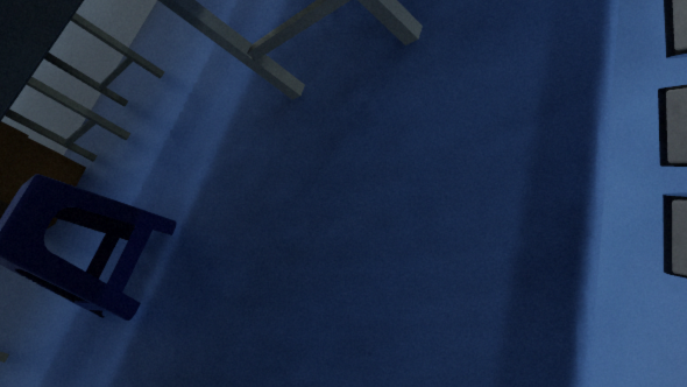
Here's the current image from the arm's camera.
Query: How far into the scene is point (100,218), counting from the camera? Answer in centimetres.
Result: Approximately 185.8 cm.
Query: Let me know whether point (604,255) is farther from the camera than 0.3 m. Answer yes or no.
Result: Yes.
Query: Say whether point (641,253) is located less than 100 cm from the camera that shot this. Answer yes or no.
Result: Yes.
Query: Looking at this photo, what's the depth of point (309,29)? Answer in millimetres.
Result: Approximately 1699 mm.
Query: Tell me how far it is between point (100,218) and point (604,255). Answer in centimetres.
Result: Approximately 171.2 cm.
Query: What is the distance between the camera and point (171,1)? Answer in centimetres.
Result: Approximately 127.3 cm.
